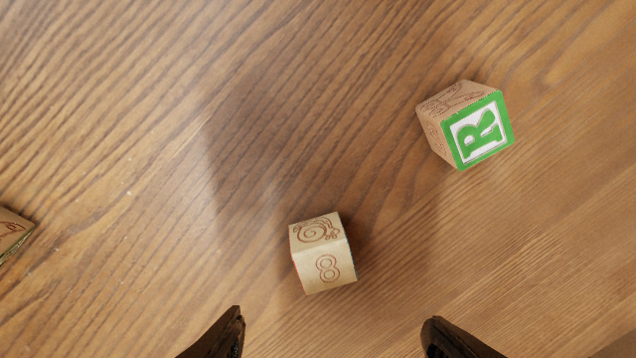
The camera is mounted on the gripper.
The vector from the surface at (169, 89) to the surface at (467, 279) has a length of 9 inches.
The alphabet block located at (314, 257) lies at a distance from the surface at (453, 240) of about 4 inches.
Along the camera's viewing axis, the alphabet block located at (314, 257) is 7 inches out.
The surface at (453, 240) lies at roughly 9 inches from the camera.
